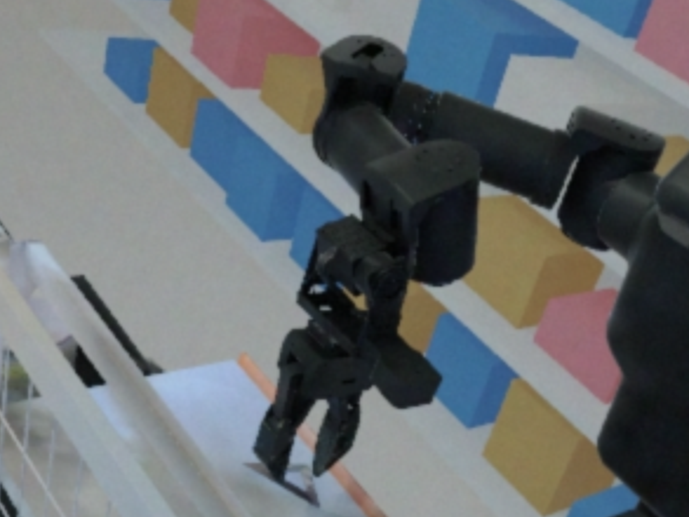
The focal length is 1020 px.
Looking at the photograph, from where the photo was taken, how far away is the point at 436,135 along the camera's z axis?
1.177 metres

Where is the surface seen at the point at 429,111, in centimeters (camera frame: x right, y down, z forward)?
(9.8, -16.5, 118.1)

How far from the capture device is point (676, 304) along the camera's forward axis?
105.2 cm

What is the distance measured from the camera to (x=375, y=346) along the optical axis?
2.973 feet

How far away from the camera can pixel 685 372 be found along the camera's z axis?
105.4cm

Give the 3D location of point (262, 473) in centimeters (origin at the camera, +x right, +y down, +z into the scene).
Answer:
(-8.3, 22.0, 105.0)

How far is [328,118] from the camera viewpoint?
108.8cm

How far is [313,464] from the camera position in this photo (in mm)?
1063

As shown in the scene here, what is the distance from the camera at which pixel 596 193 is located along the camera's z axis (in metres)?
1.160

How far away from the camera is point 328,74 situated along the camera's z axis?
1081 millimetres

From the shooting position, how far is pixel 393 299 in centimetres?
91.9

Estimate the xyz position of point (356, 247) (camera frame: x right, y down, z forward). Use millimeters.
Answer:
(12, -9, 924)
